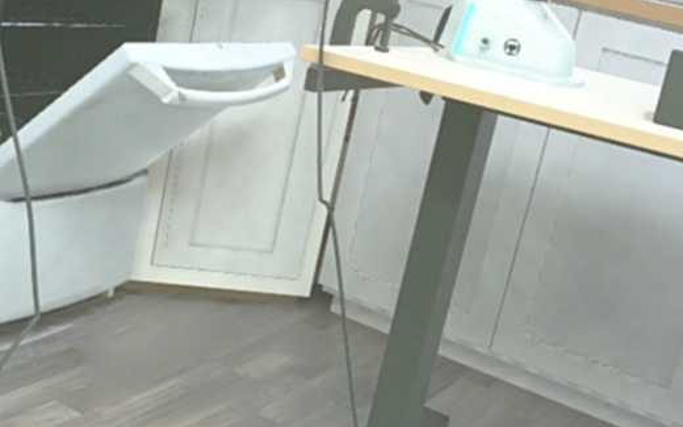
Need depth of the oven door at pixel column 129, row 134 from the camera. Report lengths in m.
1.90 m

Quick one: depth of point column 558, row 134? Report lengths in m.
2.20 m

How far is point column 527, row 266 from where the picture was taken? Report lengths in m.
2.27 m

Which one is closer up, point column 439, row 368 or point column 677, row 87?
Point column 677, row 87

What's the z-distance of point column 652, row 185 from the camera? Report lengths in m.
2.13 m

